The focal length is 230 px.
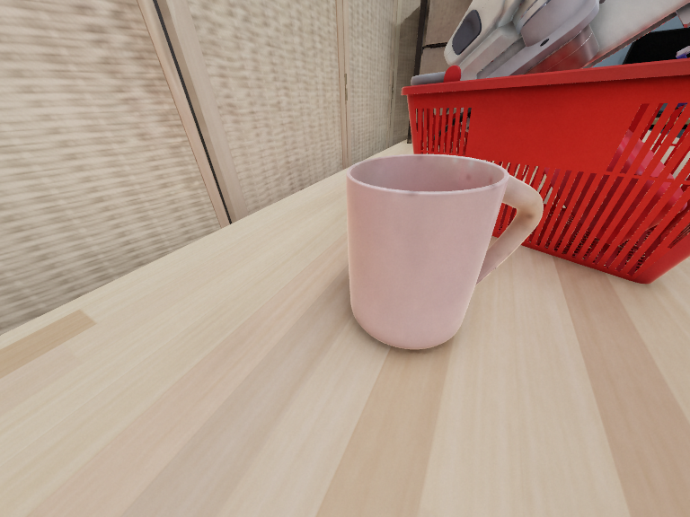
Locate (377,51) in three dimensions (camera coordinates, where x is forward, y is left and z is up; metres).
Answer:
(0.693, -0.097, 0.613)

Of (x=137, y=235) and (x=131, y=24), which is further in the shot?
(x=137, y=235)

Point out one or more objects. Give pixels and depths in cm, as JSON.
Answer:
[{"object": "red basket", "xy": [563, 138], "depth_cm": 17.5}, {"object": "pink mug", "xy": [406, 243], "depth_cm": 10.4}]

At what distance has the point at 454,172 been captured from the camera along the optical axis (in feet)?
0.480

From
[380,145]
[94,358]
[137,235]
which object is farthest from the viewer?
[380,145]

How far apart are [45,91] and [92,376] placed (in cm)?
25.1

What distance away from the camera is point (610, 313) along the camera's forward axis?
165 millimetres

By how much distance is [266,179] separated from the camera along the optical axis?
0.403m

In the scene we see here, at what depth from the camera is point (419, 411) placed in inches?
4.70

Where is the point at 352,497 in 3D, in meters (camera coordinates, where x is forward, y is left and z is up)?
(0.095, -0.003, -0.097)

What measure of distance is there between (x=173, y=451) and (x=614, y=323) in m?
0.271

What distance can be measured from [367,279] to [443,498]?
0.311 ft

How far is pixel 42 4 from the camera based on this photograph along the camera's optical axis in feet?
0.620

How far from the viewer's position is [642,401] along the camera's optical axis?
0.388 ft

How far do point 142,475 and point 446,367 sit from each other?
15.6 centimetres

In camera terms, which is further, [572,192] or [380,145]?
[380,145]

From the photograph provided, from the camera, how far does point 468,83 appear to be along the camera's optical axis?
0.638 feet

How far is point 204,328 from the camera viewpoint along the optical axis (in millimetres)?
172
